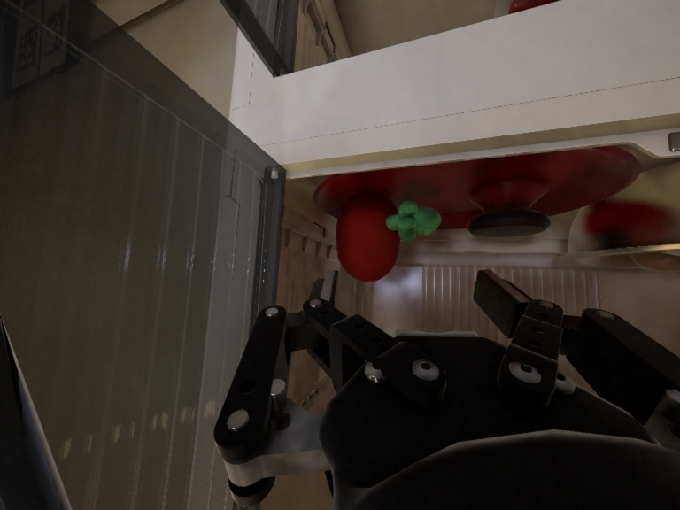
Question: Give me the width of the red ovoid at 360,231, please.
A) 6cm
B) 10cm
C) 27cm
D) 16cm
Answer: B

